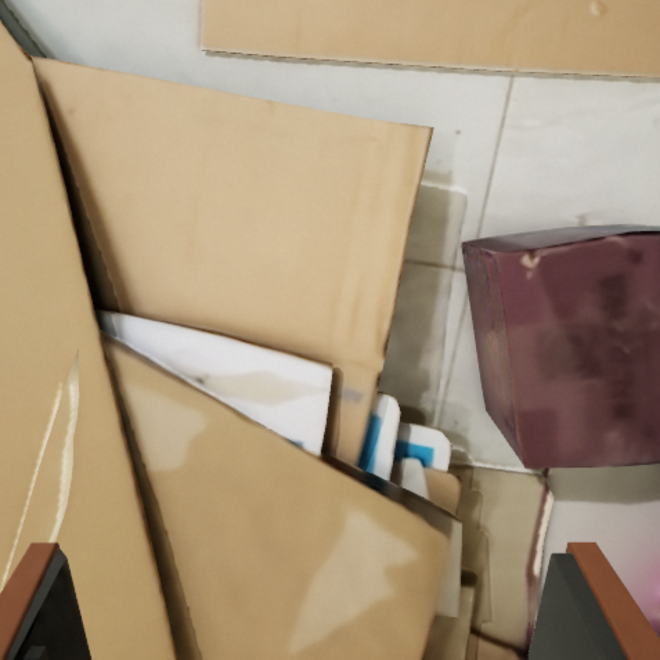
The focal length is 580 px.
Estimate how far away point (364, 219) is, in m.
0.34
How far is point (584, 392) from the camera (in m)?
0.33
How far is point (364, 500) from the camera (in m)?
0.33
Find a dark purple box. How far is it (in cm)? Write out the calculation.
Position in the image: (606, 359)
Edge pixels: (584, 225), (588, 467)
Span in the image = √((588 − 584)² + (467 − 225)²) = 242 px
Real span ≈ 14.1 cm
Distance from the camera = focal length × real span / span in the image = 580 × 14.1 / 242 = 33.8 cm
